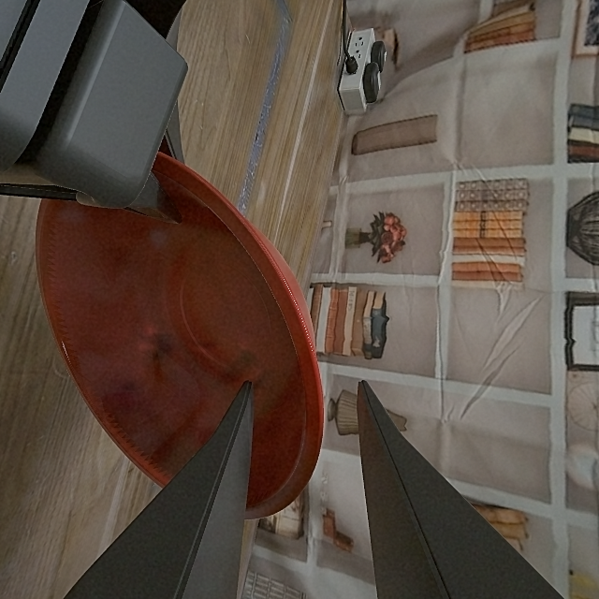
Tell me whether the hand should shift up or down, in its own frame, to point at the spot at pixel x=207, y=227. Up
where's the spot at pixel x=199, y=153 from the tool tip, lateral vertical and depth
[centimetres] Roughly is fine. 11 cm to the left, 10 cm up, 28 cm forward
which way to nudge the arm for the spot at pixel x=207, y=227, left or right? Left
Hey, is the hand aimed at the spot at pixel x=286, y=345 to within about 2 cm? Yes
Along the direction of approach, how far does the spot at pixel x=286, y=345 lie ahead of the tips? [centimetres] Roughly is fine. 4 cm
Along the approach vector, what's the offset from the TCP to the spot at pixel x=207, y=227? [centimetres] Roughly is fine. 6 cm
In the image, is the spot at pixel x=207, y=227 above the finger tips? Yes
